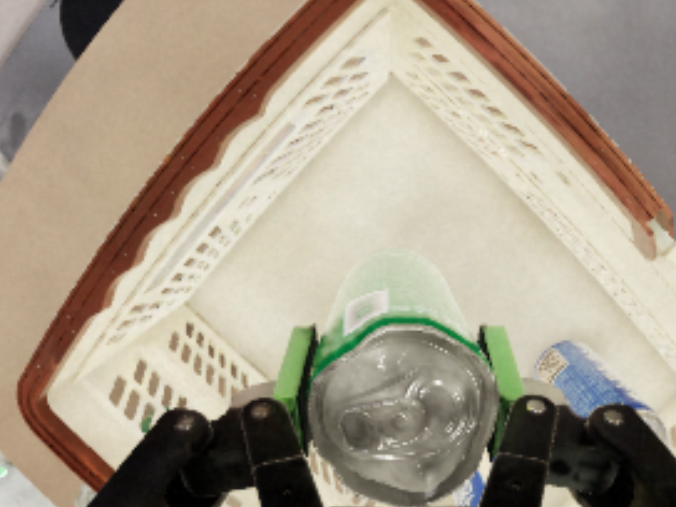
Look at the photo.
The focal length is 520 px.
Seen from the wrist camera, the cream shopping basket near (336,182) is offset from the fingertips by 42 mm left.
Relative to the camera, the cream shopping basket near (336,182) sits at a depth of 367 mm.
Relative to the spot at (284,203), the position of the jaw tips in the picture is lower.
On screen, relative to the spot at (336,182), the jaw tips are lower.
